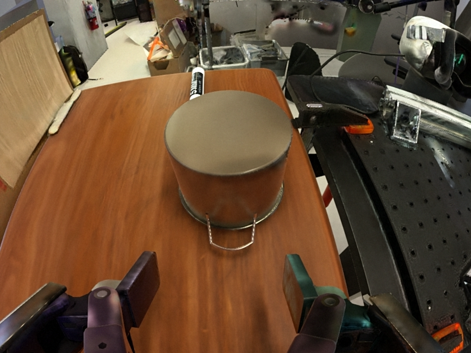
measured fingertip distance to the silver metal pot seen at <229, 159> ... 6.1 cm.
fingertip offset to the spot at pixel <399, 280> ... Right: 15.8 cm, down: 5.4 cm, forward: 3.6 cm.
left or right from the jaws to the spot at pixel <118, 208> ... Left.
